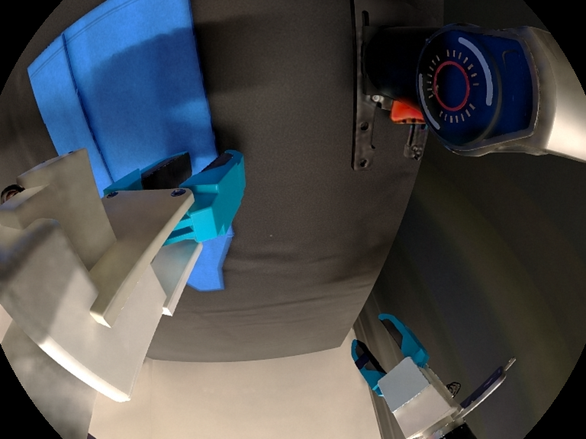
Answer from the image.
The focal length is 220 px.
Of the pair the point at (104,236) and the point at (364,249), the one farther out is the point at (364,249).
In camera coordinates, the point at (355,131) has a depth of twenty-one centimetres.
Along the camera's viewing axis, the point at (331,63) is sixteen centimetres out.
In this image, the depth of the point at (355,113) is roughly twenty centimetres.
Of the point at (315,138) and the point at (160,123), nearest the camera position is the point at (160,123).
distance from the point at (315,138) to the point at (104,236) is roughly twenty-one centimetres
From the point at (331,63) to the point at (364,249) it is thirty centimetres.
